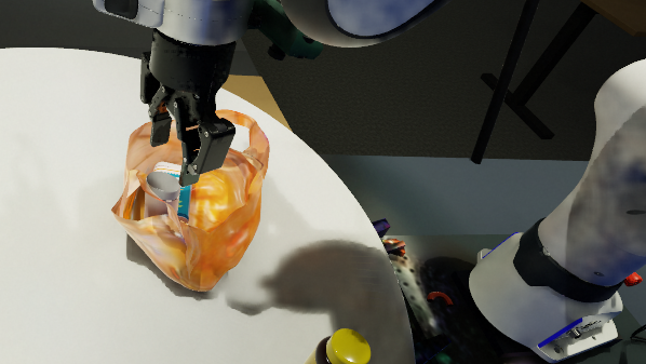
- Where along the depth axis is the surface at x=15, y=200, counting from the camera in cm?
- 60.6 centimetres
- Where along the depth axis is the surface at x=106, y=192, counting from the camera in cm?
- 67.1 centimetres
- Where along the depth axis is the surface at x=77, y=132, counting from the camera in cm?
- 72.8 centimetres
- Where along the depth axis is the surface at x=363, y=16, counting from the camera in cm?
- 31.4 centimetres
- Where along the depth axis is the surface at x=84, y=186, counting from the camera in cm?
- 66.4 centimetres
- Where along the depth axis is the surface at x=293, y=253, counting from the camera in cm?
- 72.1 centimetres
